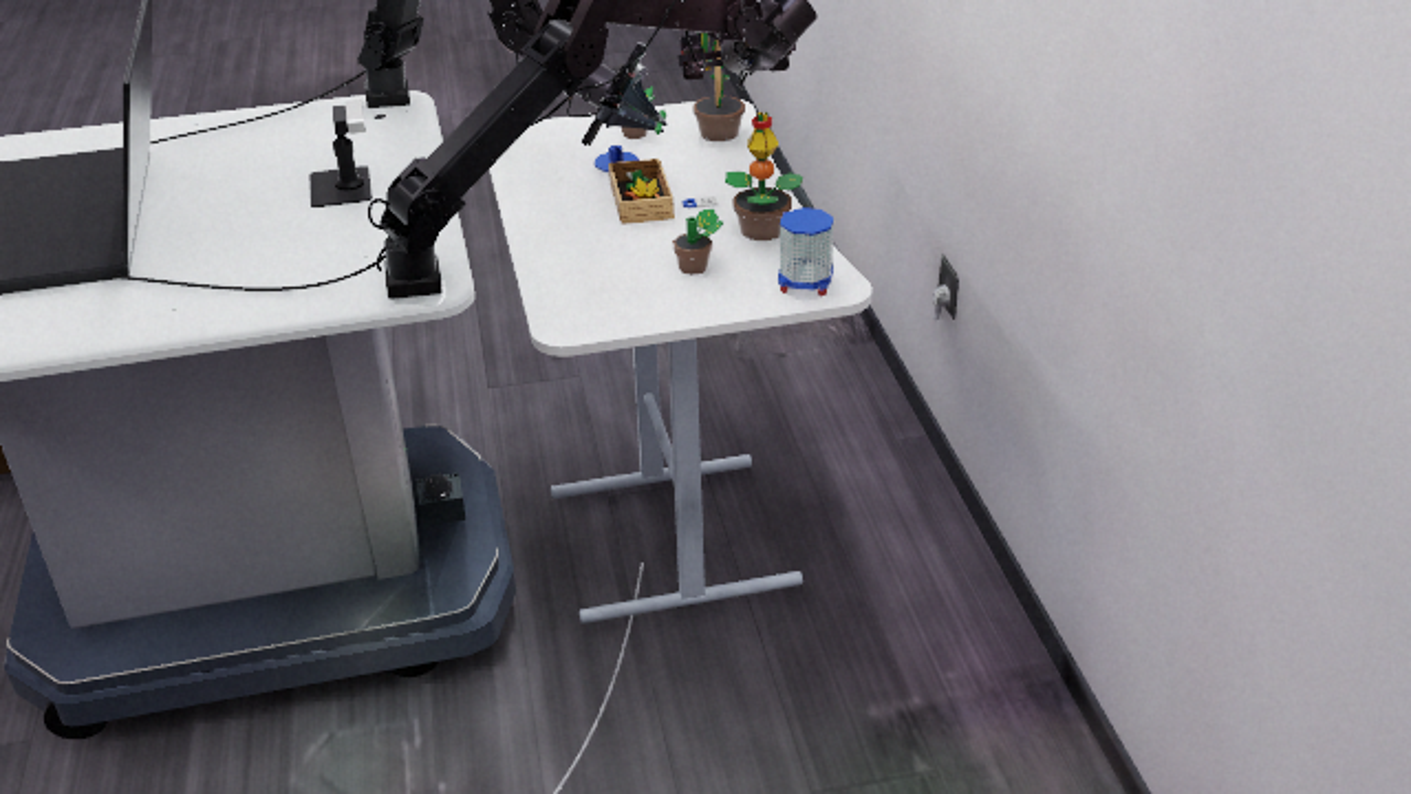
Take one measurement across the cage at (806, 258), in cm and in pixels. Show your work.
True size ≈ 10.9 cm
Edges: (805, 288), (808, 207)
Size in pixels = √((808 − 805)² + (288 − 207)²) = 81 px
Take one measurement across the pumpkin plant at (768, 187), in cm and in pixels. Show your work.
True size ≈ 9.4 cm
Edges: (731, 172), (791, 196)
Size in pixels = √((791 − 731)² + (196 − 172)²) = 65 px
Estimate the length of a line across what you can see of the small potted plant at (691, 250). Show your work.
True size ≈ 9.4 cm
Edges: (684, 273), (705, 209)
Size in pixels = √((705 − 684)² + (273 − 209)²) = 67 px
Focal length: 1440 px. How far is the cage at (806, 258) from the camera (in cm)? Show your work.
Distance from the camera = focal length × true size ÷ size in pixels = 1440 × 10.9 ÷ 81 = 193.8 cm
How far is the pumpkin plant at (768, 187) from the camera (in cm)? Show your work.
Distance from the camera = focal length × true size ÷ size in pixels = 1440 × 9.4 ÷ 65 = 208.2 cm
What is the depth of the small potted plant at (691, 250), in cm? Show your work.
Distance from the camera = focal length × true size ÷ size in pixels = 1440 × 9.4 ÷ 67 = 202.0 cm
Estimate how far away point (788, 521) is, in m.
2.58
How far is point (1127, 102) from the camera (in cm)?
180.0
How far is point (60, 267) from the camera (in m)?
1.84
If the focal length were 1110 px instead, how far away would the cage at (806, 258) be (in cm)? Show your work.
Distance from the camera = focal length × true size ÷ size in pixels = 1110 × 10.9 ÷ 81 = 149.4 cm
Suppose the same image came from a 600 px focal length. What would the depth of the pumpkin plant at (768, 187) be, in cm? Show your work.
Distance from the camera = focal length × true size ÷ size in pixels = 600 × 9.4 ÷ 65 = 86.8 cm
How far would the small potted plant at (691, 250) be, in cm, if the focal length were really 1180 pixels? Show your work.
Distance from the camera = focal length × true size ÷ size in pixels = 1180 × 9.4 ÷ 67 = 165.6 cm
